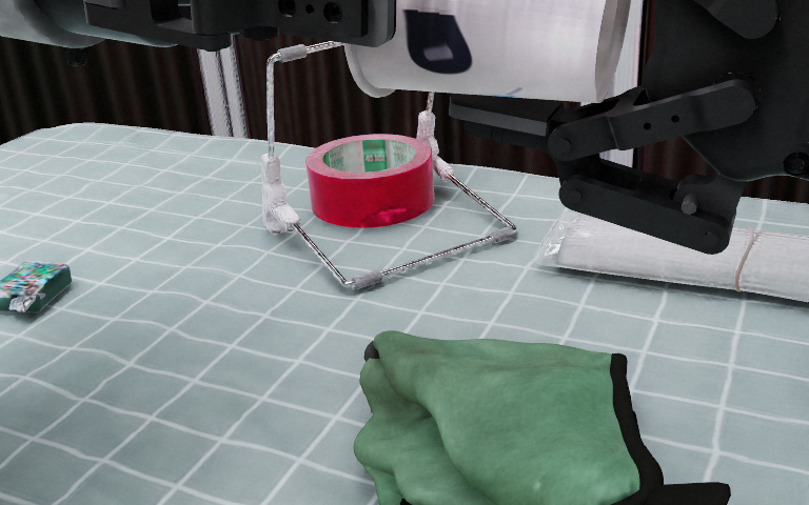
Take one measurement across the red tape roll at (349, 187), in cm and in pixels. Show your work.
Physical size: about 10.0 cm
Edges: (308, 185), (432, 176)
Apparent size = sqrt((432 - 308)^2 + (185 - 176)^2) = 124 px
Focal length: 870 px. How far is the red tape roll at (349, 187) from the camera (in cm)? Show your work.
Distance from the camera = focal length * physical size / apparent size = 870 * 10.0 / 124 = 70.2 cm
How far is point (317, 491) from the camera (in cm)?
42.6
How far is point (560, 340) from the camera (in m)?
0.53
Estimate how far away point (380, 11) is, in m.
0.27
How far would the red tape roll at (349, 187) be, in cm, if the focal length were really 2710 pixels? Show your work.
Distance from the camera = focal length * physical size / apparent size = 2710 * 10.0 / 124 = 218.5 cm
